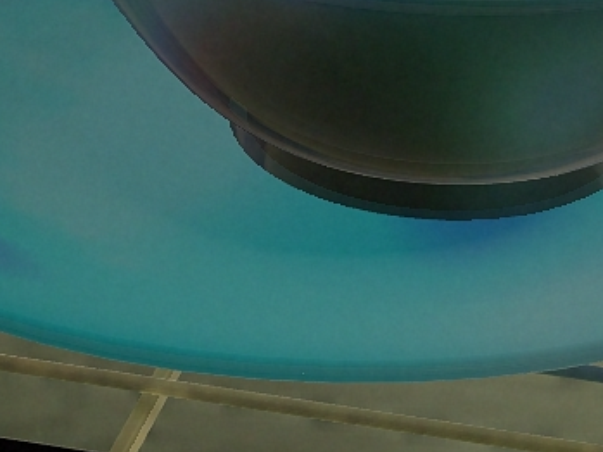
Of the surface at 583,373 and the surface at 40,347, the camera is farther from the surface at 40,347.
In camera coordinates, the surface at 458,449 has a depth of 0.52m.
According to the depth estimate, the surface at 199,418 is 0.53m from the camera.
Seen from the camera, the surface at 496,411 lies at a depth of 0.53m.
